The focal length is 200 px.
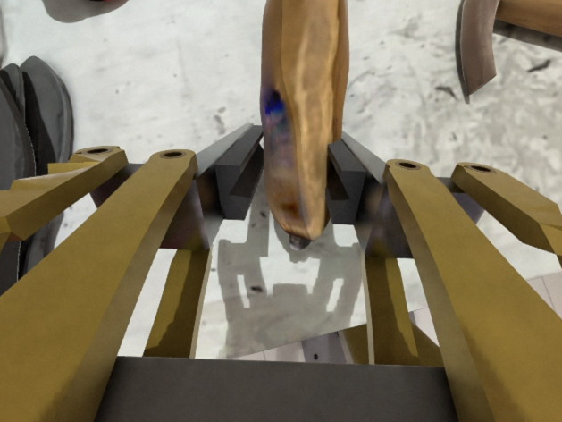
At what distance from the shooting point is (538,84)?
0.140m

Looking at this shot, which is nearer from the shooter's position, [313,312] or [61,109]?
[313,312]

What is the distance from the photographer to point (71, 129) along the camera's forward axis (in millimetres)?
183

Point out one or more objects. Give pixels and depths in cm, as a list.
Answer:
- brown shoe form (293, 190): 8.6 cm

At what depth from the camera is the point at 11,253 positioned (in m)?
0.153

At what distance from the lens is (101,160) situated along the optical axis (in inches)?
1.85

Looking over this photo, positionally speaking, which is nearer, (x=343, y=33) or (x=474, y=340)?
(x=474, y=340)

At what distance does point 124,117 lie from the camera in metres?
0.178

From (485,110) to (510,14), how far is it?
6.8 centimetres

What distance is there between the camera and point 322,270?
154mm

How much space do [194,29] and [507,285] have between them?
245mm

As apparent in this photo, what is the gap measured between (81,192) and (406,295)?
0.589 feet

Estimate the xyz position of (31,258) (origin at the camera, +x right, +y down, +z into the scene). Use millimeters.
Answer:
(-189, 36, 171)

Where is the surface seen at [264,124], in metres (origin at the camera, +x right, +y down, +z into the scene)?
(-0.008, -0.043, 0.101)

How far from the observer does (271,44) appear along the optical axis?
7.8 cm

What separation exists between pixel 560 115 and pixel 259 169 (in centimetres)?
22.8

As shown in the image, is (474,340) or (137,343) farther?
(137,343)

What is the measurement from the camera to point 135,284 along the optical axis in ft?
0.075
